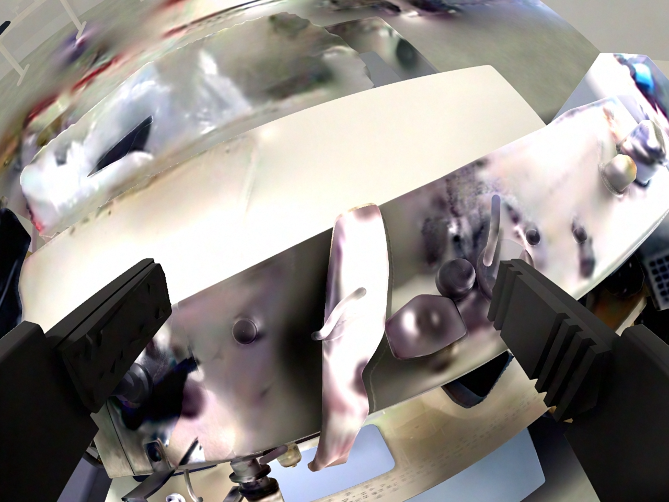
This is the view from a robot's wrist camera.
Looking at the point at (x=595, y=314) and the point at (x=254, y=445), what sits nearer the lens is the point at (x=254, y=445).
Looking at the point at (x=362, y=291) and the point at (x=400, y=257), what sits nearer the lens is the point at (x=362, y=291).
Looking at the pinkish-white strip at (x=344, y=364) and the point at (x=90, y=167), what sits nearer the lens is the pinkish-white strip at (x=344, y=364).
